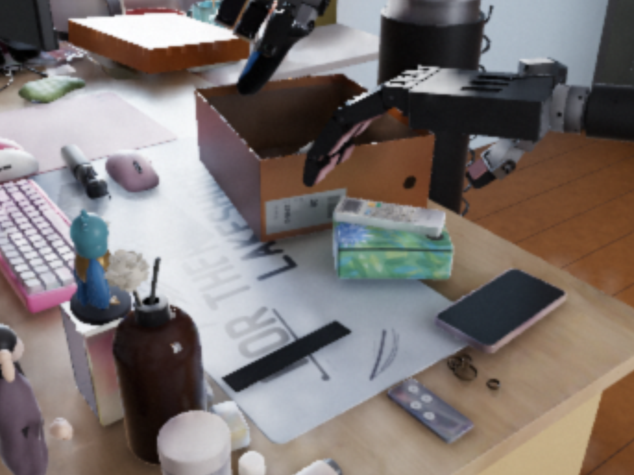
Distance of the black smartphone at x=505, y=302 from the lens? (in cm) 84.6
In this picture, how far from the camera is the spot at pixel x=276, y=106? (in cm) 121.5
For the spot at pixel x=337, y=87 and the spot at pixel x=233, y=80, which is farther from the camera? spot at pixel x=233, y=80
camera-to-spot at pixel x=313, y=2 minus camera-to-spot at pixel x=448, y=111? (in cm) 41.1
What's the camera depth reading for the spot at pixel x=30, y=440? (in cm) 51.5
